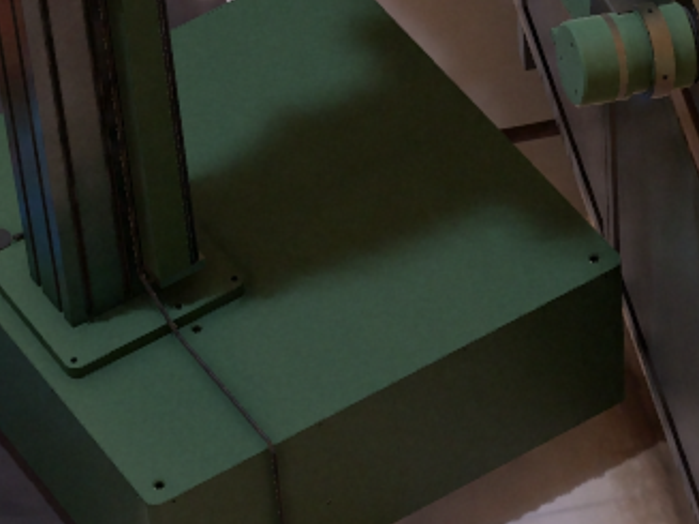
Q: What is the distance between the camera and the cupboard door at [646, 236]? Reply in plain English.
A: The cupboard door at [646, 236] sits about 458 cm away.
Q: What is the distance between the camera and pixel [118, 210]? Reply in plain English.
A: Pixel [118, 210] sits about 453 cm away.
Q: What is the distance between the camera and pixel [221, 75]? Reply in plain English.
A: Pixel [221, 75] sits about 482 cm away.
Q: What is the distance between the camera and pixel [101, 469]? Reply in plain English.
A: Pixel [101, 469] sits about 454 cm away.
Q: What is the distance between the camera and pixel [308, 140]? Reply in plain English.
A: Pixel [308, 140] sits about 475 cm away.
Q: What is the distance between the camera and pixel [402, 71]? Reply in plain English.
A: Pixel [402, 71] sits about 481 cm away.
